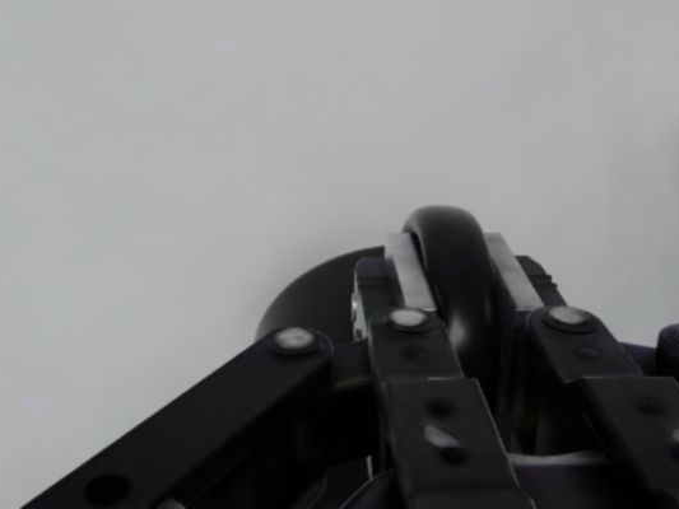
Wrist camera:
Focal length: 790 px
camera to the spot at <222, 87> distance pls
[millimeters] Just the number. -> 217
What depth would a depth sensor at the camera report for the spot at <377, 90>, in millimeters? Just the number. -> 228
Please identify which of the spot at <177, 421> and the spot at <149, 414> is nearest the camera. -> spot at <177, 421>
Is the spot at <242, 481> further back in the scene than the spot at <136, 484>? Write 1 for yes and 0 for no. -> 1
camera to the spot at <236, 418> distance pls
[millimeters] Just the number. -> 100
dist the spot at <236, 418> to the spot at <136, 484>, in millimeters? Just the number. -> 16
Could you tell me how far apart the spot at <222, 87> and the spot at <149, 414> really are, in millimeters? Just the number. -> 113
